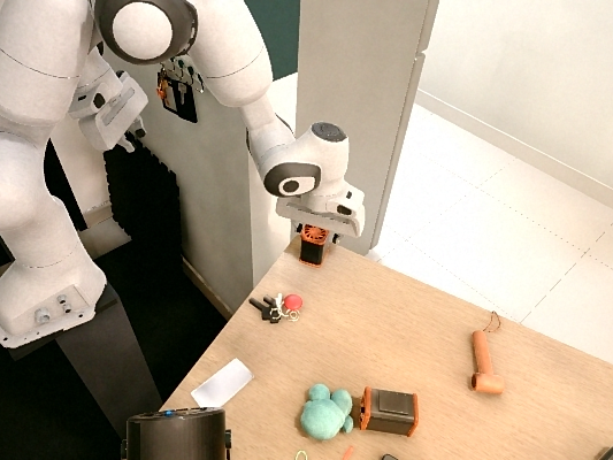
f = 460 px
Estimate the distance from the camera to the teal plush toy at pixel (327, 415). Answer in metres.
0.81 m.
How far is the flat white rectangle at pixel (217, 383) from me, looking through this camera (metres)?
0.89 m.
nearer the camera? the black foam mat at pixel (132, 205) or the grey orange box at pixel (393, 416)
The grey orange box.
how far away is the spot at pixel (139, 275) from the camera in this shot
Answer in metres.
1.98 m.
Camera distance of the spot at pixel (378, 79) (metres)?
1.37 m.
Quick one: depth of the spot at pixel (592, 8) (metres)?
2.12 m.
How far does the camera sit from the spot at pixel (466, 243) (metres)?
2.23 m.
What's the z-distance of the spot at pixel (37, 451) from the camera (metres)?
1.48 m.
